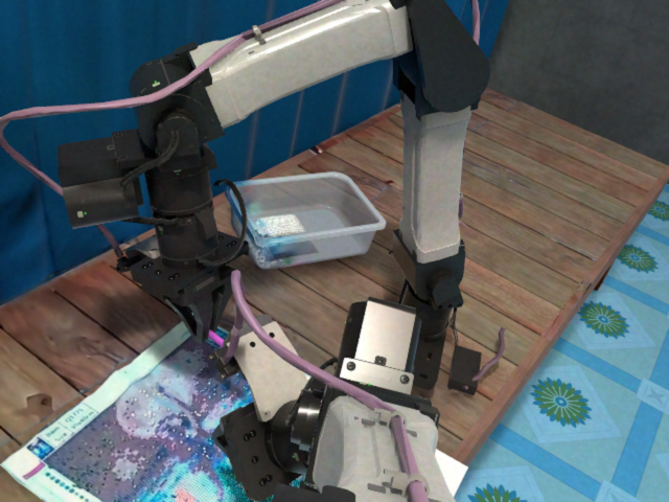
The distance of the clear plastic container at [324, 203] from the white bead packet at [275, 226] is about 11.8 cm.
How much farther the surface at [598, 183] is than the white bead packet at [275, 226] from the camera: 33.3 cm.
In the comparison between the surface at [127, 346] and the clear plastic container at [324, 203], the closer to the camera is the surface at [127, 346].
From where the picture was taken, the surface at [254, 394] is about 55.0 cm away.
